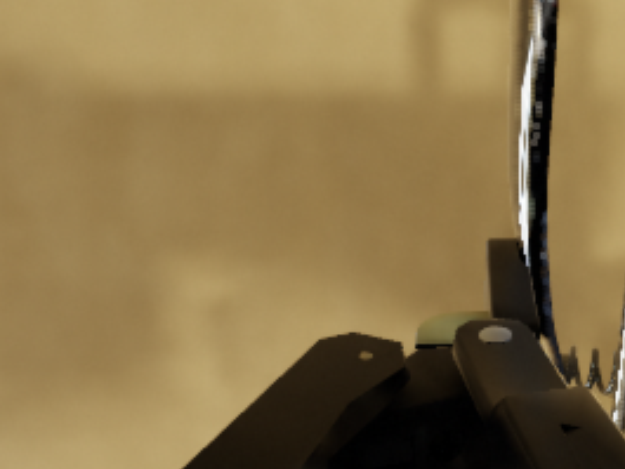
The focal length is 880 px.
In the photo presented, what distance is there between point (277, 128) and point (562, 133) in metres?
0.081

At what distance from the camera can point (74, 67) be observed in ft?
0.853

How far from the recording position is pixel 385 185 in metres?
0.259

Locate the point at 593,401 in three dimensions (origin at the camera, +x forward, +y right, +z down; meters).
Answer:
(0.097, 0.032, 0.019)

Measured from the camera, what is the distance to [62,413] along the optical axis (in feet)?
1.036

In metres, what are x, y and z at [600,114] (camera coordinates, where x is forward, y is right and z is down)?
(0.238, 0.080, -0.034)

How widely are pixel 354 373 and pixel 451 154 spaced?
146mm

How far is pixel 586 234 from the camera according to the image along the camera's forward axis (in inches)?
10.01

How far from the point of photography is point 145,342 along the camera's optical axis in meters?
0.297

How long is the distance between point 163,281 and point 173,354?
2.7cm

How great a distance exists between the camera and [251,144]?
261mm

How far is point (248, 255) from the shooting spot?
0.908ft

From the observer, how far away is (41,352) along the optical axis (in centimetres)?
30.5

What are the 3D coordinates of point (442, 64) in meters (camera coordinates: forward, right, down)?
(0.241, 0.036, -0.046)

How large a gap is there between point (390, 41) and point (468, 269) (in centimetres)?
7.3

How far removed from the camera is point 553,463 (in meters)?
0.087
